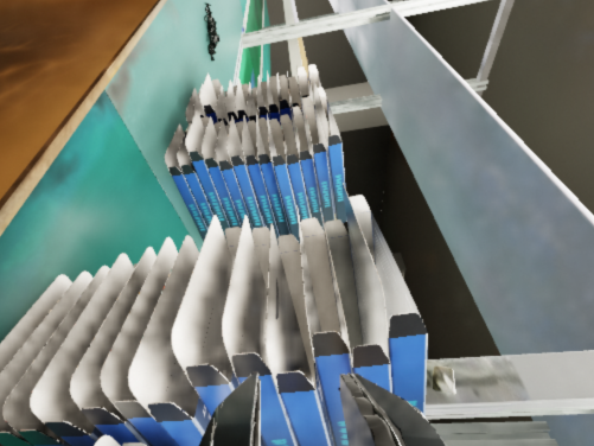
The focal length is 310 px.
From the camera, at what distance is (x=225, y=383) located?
0.409 feet

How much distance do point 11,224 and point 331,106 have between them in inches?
53.37

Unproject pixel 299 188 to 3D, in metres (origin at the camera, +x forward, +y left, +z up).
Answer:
(0.417, -0.001, 0.048)

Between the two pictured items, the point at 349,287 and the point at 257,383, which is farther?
the point at 349,287

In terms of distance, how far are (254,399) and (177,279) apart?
10.9 cm

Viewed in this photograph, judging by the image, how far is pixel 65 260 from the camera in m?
0.20

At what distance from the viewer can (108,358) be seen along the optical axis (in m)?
0.12

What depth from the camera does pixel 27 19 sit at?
13.55 inches

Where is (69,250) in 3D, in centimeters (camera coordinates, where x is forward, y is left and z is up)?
(20.7, 16.4, -2.0)

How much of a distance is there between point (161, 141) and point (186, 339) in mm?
315

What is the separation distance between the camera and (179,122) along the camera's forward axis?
1.429ft

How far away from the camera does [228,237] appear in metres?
0.20

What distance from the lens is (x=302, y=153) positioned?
0.37 metres

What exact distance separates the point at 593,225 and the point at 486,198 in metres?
0.24

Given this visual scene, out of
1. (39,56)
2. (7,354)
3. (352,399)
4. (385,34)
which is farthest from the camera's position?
(385,34)

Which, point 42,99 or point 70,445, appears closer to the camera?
point 70,445

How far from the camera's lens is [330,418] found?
0.16 metres

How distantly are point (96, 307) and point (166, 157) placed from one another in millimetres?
260

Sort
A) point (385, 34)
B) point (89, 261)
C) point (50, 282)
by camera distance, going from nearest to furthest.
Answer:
1. point (50, 282)
2. point (89, 261)
3. point (385, 34)

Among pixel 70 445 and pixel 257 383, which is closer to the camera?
pixel 257 383

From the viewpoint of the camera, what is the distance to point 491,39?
1239 mm

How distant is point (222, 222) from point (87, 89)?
0.869ft

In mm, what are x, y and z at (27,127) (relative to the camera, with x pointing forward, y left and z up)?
(182, 176, 62)
